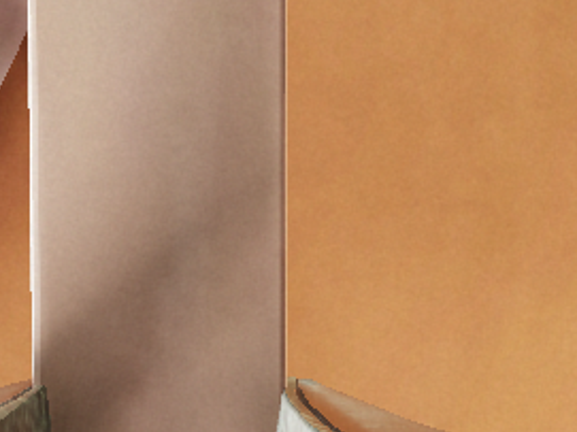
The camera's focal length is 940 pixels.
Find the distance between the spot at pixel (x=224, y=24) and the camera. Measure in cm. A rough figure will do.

9 cm.

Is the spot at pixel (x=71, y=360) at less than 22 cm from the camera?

Yes.

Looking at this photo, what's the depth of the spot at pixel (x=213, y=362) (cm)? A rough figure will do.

9 cm.

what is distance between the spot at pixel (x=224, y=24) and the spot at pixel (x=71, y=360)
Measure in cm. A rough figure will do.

4 cm.

